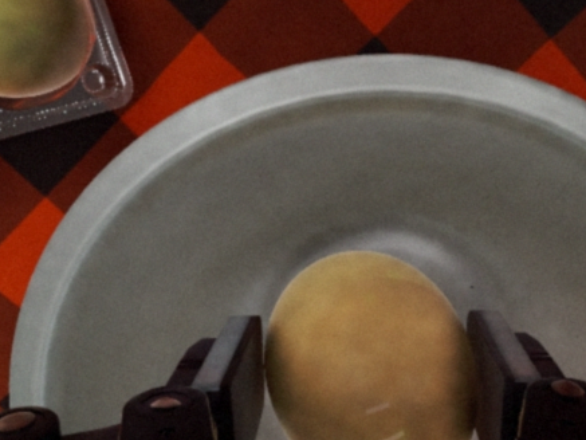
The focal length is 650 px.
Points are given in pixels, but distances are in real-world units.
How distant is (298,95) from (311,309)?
48mm

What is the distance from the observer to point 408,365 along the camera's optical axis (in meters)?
0.11

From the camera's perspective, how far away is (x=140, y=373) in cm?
20.9

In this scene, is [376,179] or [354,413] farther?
[376,179]

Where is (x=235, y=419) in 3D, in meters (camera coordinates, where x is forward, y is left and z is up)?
(0.108, 0.009, -0.033)

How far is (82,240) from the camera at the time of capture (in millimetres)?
160

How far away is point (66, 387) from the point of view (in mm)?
178

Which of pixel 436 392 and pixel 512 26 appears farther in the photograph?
pixel 512 26

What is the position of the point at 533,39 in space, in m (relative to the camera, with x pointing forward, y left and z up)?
(0.206, -0.078, 0.058)

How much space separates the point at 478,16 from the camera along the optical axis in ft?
0.68

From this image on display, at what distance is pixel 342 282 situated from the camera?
0.13 metres

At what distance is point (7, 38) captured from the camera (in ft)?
0.56

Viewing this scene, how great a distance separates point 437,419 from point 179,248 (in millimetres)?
112

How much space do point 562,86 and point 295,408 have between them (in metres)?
0.15

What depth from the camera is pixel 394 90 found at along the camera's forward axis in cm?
14.2

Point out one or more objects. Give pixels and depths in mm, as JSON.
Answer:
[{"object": "egg", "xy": [392, 433], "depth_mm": 108}]

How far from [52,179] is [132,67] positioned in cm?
4.9

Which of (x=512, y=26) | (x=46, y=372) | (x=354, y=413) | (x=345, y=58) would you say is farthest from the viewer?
(x=512, y=26)
